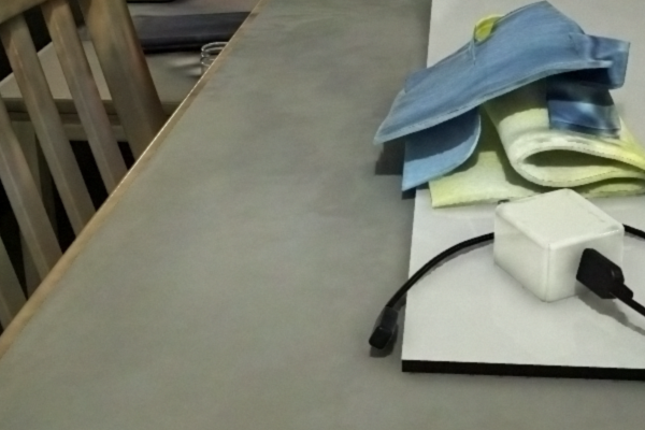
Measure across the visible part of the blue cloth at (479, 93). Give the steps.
Actual size ≈ 14.2 cm
Endpoints: (384, 118), (628, 55)
Apparent size = sqrt((628 - 384)^2 + (118 - 55)^2) = 252 px
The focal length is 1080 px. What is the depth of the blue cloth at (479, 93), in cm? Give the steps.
Distance = focal length * actual size / apparent size = 1080 * 14.2 / 252 = 60.9 cm
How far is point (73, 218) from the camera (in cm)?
80.0
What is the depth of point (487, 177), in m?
0.57
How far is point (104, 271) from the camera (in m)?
0.50
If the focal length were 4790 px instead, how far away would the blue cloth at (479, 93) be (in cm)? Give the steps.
Distance = focal length * actual size / apparent size = 4790 * 14.2 / 252 = 269.9 cm
